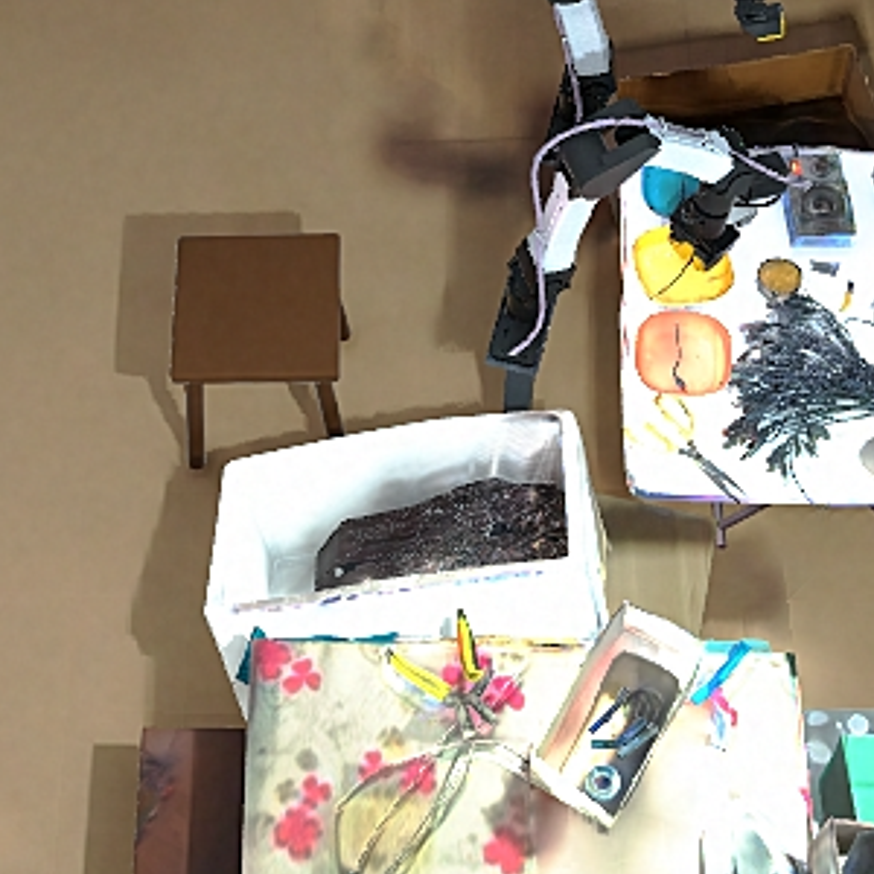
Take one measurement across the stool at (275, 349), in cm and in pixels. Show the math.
Actual size ~ 28.0 cm
Opposite edges: (171, 353), (340, 347)
Size in the image = sqrt((340 - 171)**2 + (353 - 347)**2) = 169 px
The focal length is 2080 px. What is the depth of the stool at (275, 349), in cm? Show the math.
Depth = focal length * actual size / size in the image = 2080 * 28.0 / 169 = 344.6 cm
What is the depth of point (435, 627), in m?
3.057
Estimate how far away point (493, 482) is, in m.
3.274
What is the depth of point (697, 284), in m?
3.195
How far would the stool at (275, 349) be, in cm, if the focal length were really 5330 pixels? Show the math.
Depth = focal length * actual size / size in the image = 5330 * 28.0 / 169 = 883.1 cm
